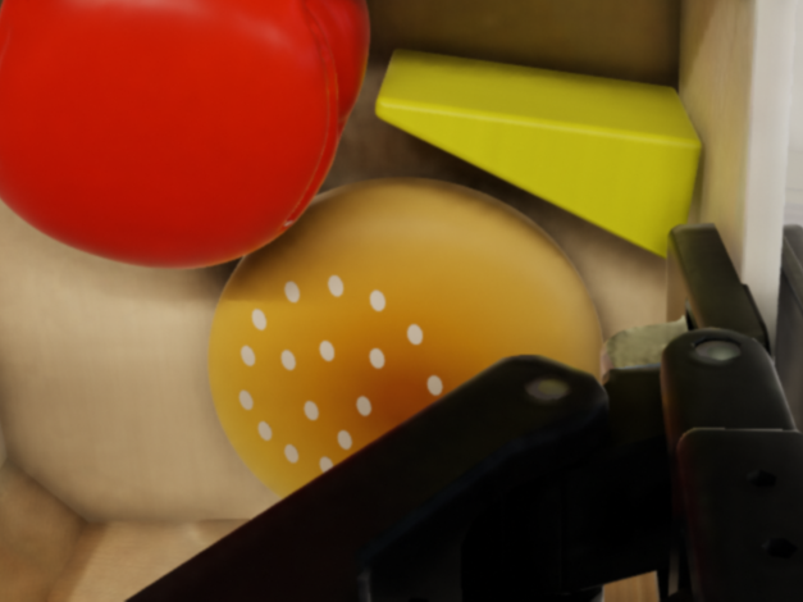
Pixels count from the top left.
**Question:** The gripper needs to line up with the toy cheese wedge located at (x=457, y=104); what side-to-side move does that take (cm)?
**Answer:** left 3.8

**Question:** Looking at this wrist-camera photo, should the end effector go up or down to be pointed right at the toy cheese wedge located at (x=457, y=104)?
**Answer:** up

